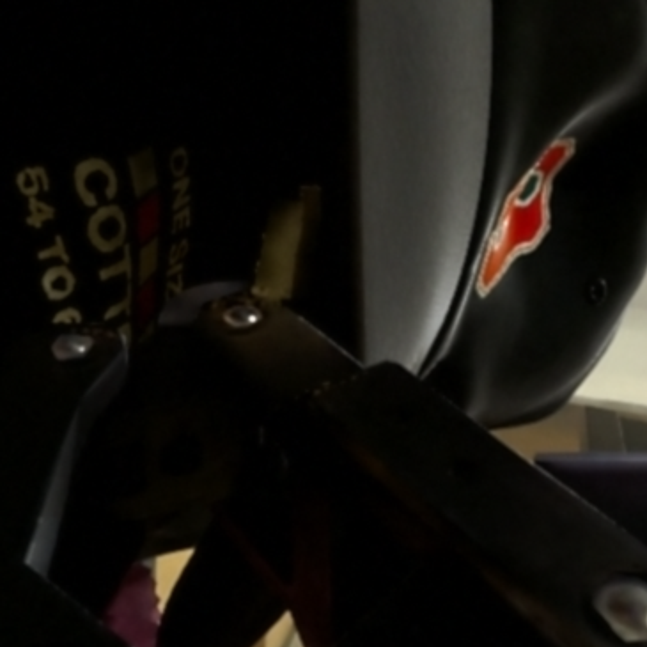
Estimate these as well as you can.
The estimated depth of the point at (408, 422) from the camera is 4 inches.
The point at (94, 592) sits 4 inches from the camera.
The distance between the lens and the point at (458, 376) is 9 inches.
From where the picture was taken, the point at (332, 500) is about 4 inches away.
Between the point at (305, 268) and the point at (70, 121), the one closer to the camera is the point at (305, 268).
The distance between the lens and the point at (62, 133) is 7 inches.
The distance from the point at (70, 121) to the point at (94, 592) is 3 inches.
